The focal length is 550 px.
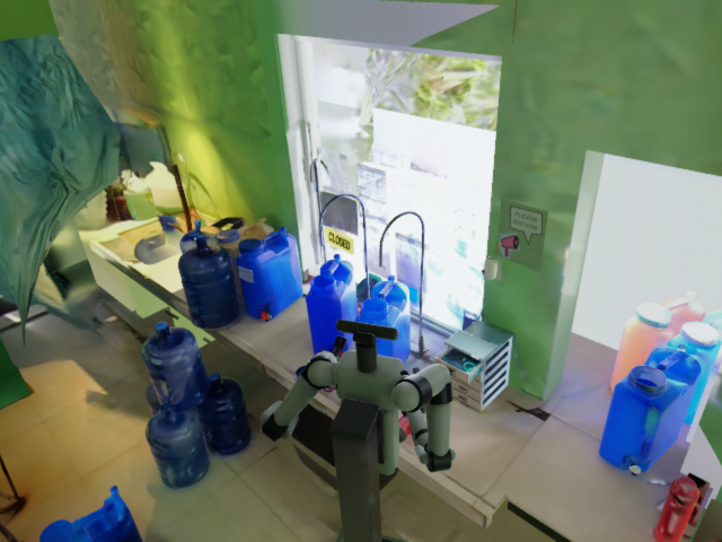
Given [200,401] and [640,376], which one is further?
[200,401]

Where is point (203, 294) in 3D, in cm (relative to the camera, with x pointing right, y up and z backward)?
(-78.2, -11.5, -271.5)

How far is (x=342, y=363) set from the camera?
5.295ft

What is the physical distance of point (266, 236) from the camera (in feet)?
9.856

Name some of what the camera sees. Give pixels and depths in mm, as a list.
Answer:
- big dark blue water bottle [199, 283]: 2687 mm
- red bottle [685, 497]: 1603 mm
- blue jerrycan [279, 269]: 2841 mm

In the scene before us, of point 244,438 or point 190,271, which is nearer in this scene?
point 190,271

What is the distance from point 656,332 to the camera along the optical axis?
205.8cm

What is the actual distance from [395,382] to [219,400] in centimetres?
153.3

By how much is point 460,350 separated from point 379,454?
2.114 feet

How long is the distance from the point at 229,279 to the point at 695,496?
211.7 centimetres

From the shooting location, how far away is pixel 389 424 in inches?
64.08

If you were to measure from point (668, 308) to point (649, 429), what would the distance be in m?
0.552

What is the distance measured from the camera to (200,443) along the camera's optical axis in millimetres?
2769

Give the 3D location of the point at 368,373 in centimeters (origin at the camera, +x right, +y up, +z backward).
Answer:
(2.1, -29.4, -157.2)

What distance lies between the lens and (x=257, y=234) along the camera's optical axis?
3.049 meters

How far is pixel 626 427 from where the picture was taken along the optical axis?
1869 mm

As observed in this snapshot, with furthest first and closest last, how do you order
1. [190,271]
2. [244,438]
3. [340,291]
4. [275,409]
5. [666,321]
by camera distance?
[244,438] > [190,271] > [340,291] > [666,321] > [275,409]

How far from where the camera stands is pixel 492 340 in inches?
87.36
